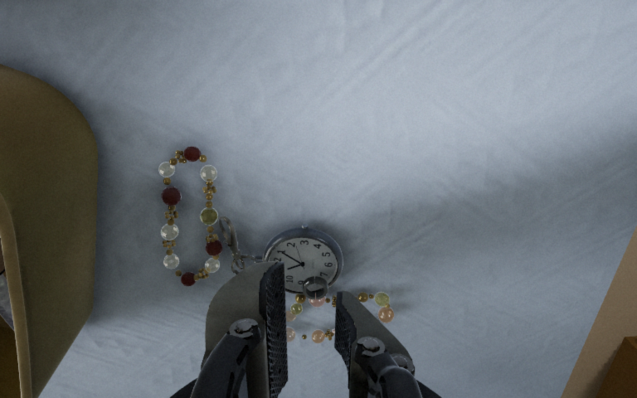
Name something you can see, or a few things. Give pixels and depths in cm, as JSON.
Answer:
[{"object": "bead bracelet", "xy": [388, 316], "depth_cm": 18.1}]

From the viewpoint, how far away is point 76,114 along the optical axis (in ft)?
0.44

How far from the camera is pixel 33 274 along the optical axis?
119 mm

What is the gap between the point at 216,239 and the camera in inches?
6.30

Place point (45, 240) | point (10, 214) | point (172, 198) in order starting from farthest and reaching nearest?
point (172, 198) → point (45, 240) → point (10, 214)

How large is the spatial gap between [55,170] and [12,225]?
0.091 ft

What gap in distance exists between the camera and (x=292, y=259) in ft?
0.55

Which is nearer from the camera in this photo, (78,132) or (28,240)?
(28,240)

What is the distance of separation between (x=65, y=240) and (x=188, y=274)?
2.19 inches

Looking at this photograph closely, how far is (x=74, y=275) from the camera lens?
0.15 meters

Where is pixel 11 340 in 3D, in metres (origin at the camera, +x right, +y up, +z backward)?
(-0.172, -0.079, -0.186)

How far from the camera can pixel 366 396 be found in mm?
106

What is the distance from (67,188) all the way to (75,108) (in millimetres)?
34

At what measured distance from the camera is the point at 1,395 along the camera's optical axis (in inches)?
6.56

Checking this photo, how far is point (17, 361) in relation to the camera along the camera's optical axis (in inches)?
7.07

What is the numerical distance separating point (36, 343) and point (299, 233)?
115mm

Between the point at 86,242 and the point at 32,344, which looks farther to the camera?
the point at 86,242

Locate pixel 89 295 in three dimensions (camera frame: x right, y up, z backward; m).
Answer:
(-0.124, -0.052, -0.180)
